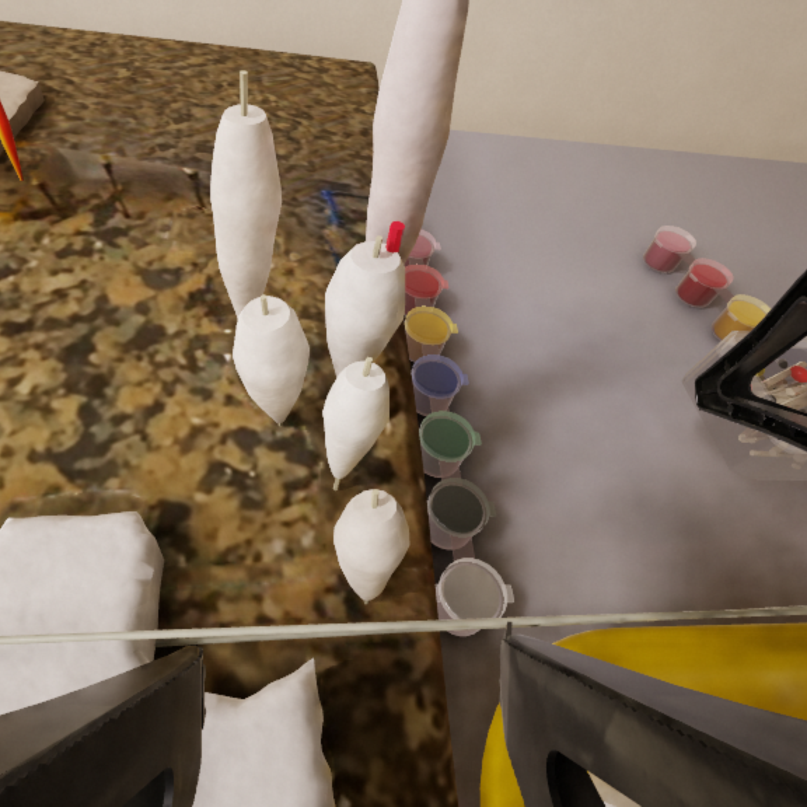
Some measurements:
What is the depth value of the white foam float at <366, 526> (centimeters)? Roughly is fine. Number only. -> 12
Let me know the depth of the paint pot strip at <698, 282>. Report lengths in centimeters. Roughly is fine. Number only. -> 31
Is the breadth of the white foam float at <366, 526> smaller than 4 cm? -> Yes
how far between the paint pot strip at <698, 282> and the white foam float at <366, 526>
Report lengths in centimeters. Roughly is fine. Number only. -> 29
